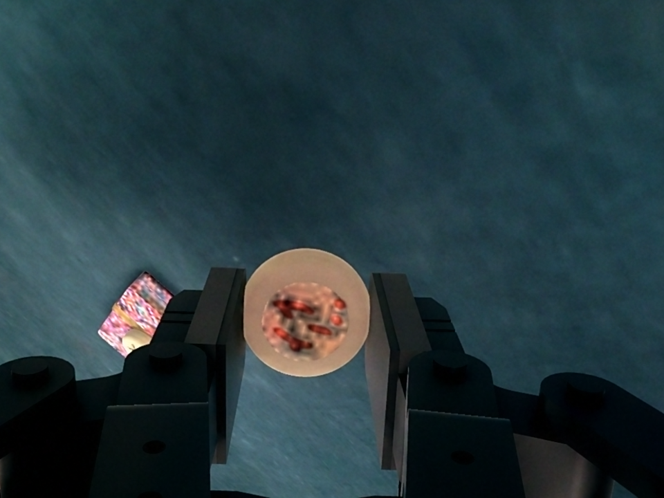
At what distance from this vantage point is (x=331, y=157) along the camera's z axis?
0.321 metres

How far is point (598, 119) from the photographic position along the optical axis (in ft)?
0.823

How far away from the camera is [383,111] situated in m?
0.292

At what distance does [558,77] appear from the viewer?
24.8cm

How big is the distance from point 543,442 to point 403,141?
19.9cm

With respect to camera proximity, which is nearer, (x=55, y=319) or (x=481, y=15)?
(x=481, y=15)

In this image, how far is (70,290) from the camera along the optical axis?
532 millimetres

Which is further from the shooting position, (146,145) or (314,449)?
(314,449)

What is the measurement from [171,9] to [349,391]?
0.225 meters

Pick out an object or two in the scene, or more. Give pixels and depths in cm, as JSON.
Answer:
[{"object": "small cream disc", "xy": [320, 294], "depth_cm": 15.3}]

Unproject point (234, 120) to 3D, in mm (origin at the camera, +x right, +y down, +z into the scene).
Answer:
(-41, -55, 334)

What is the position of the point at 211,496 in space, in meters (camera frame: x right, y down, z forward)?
(-0.014, 0.028, 0.089)

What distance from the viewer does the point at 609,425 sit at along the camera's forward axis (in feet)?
0.340

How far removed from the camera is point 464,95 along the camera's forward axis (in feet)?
0.884

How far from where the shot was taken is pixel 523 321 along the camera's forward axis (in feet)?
1.078

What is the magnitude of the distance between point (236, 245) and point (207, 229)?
18 millimetres

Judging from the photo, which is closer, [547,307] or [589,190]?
[589,190]

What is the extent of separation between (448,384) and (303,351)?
0.166 ft
